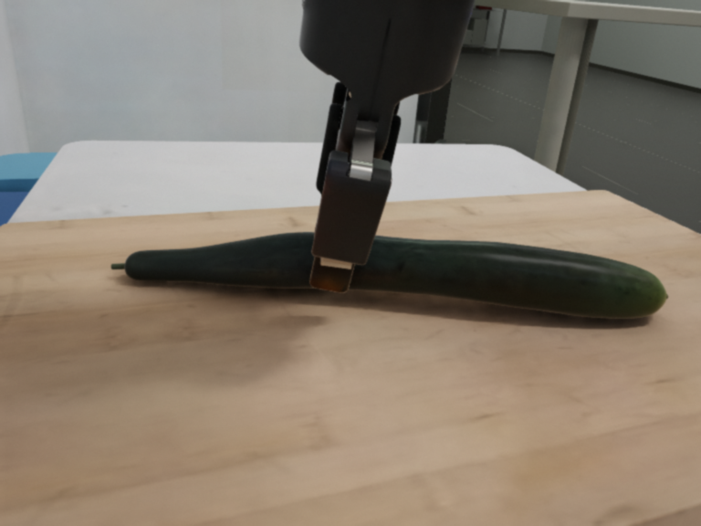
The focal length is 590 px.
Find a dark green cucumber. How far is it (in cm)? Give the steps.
Position in the image: (559, 279)
Edge pixels: (506, 305), (513, 243)
Size in the image = sqrt((513 - 506)^2 + (305 - 243)^2) = 62 px
Actual size: about 3.8 cm
Depth = focal length * actual size / size in the image = 590 * 3.8 / 62 = 36.2 cm
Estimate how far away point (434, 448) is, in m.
0.255
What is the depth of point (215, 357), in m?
0.303
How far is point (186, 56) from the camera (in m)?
1.059
